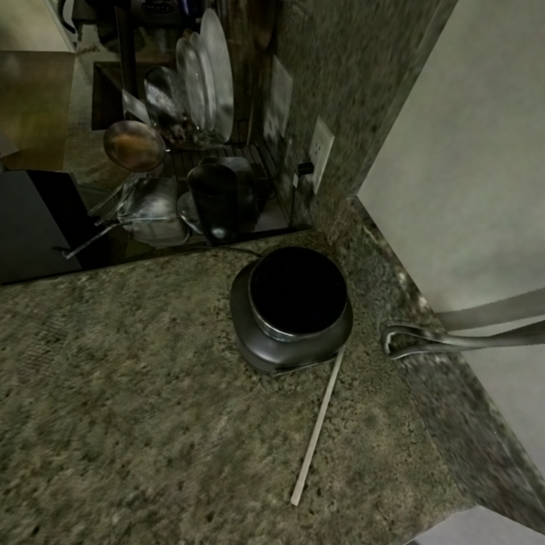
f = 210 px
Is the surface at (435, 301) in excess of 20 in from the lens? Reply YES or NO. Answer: NO
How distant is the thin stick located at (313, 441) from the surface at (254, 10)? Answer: 33.4 in
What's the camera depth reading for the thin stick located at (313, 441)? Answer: 10.2 in
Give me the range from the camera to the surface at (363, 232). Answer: 13.9 in
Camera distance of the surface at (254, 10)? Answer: 21.4 in
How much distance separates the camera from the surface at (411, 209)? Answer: 11.4 in
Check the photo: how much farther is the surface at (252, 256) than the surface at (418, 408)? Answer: 5.3 in
